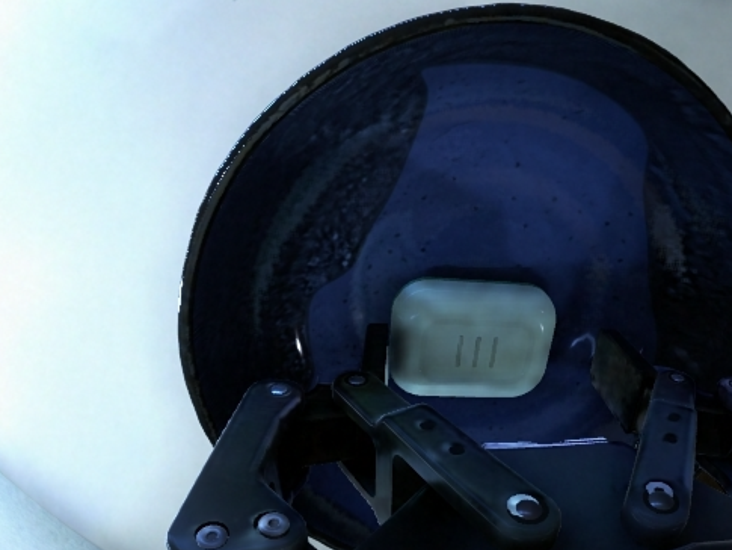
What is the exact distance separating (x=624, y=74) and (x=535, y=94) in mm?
31

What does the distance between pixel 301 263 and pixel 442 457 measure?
0.099 metres

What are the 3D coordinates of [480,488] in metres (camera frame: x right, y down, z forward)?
(0.018, 0.035, 0.071)

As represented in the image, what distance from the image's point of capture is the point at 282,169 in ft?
0.439

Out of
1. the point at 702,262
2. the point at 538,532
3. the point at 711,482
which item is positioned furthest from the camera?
the point at 711,482

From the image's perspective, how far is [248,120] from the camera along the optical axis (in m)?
0.172

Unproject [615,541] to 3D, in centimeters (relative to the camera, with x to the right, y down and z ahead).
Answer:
(4.1, 4.4, 6.3)

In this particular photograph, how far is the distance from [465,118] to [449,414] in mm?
114

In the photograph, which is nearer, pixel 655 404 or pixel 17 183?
pixel 655 404

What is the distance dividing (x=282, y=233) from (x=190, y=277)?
0.042 m

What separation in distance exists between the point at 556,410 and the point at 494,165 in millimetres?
100

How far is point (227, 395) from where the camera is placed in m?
0.149

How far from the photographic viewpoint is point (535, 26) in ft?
0.316

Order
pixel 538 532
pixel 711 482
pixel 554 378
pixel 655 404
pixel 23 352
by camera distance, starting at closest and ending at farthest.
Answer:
pixel 538 532, pixel 655 404, pixel 554 378, pixel 23 352, pixel 711 482

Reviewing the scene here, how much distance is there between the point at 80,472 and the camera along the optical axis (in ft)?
0.781

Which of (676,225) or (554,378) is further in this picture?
(554,378)

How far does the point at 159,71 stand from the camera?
168 millimetres

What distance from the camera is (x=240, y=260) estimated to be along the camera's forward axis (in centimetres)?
14.4

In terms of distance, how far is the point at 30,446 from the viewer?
0.237 meters

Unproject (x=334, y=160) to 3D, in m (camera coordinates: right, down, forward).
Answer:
(-0.010, -0.036, 0.147)

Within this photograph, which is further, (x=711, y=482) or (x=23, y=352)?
(x=711, y=482)

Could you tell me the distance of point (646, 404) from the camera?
0.382ft
